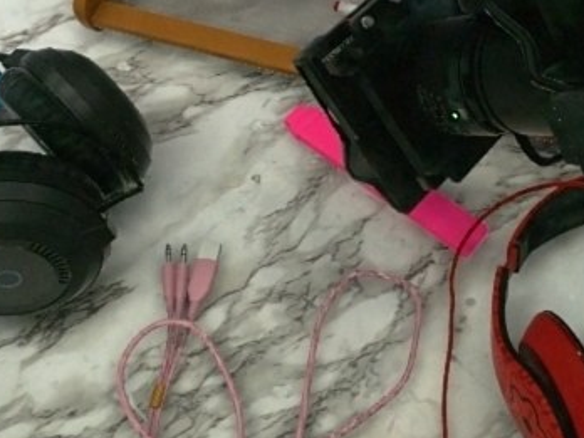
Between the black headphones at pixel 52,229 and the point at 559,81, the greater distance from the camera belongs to the black headphones at pixel 52,229.
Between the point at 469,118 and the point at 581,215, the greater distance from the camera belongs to the point at 581,215.
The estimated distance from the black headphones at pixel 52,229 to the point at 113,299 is 82 millimetres.
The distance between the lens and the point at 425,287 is 492 millimetres.
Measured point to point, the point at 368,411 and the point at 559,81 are 258 millimetres apart.
